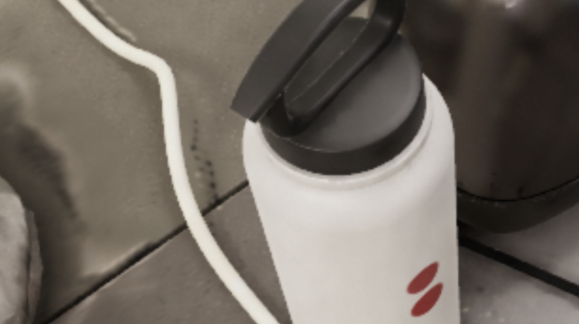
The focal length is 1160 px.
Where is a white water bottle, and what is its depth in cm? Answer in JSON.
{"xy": [321, 230], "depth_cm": 47.3}
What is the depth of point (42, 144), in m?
0.746
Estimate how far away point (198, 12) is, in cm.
80.2
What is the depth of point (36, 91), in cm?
77.1
